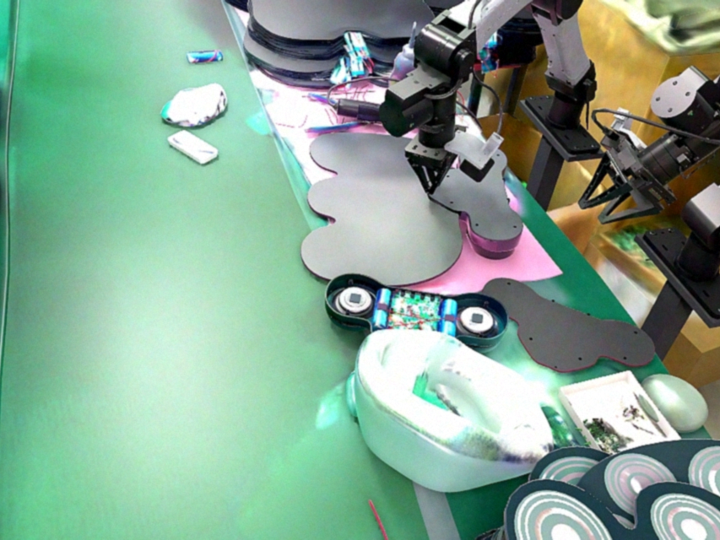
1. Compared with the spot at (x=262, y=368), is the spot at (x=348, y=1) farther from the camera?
yes
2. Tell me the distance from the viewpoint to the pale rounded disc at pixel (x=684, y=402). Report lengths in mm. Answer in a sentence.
Seen from the camera, the pale rounded disc at pixel (x=684, y=402) lies at a depth of 1003 mm.
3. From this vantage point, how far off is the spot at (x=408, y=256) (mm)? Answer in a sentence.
From where the picture was taken, the spot at (x=408, y=256) is about 1165 mm away.
